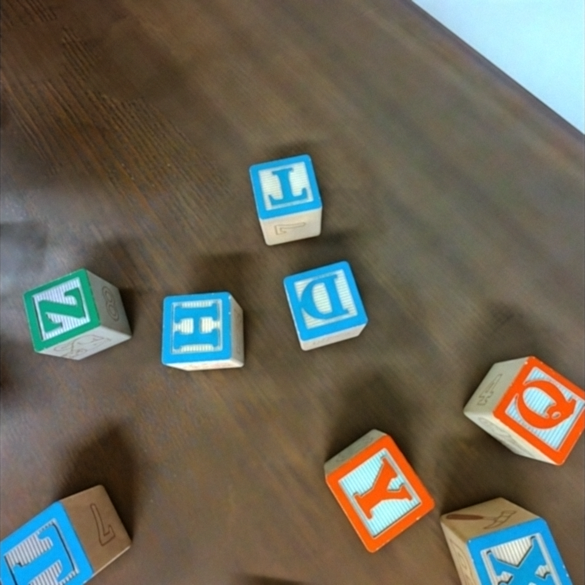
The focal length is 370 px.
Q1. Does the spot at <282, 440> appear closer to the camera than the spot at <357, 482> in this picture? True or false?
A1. False.

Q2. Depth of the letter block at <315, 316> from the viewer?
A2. 15.8 centimetres.

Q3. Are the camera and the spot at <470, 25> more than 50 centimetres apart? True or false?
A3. False.

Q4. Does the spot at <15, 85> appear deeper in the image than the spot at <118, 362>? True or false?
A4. True.

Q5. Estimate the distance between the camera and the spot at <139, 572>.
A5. 16.2 centimetres.

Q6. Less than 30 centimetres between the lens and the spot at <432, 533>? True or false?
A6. True.

